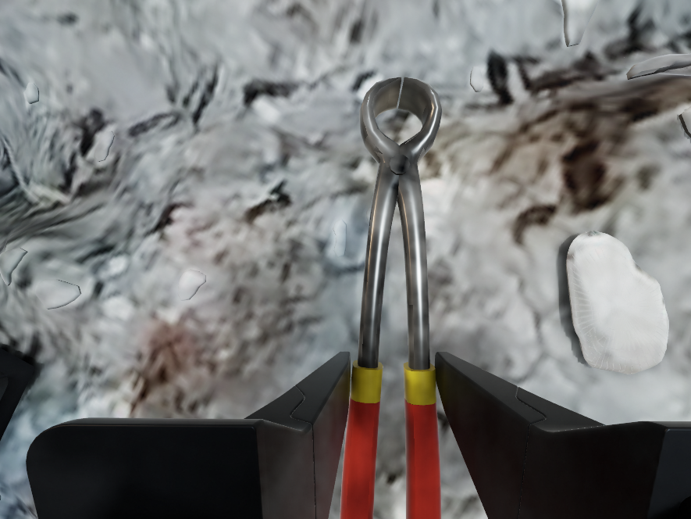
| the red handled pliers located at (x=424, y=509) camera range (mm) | 89 |
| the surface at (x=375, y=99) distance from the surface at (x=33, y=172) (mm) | 247 |
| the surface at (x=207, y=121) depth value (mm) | 177 |
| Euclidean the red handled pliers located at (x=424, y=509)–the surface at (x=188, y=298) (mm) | 149 |
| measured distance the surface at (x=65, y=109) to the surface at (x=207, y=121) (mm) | 99 |
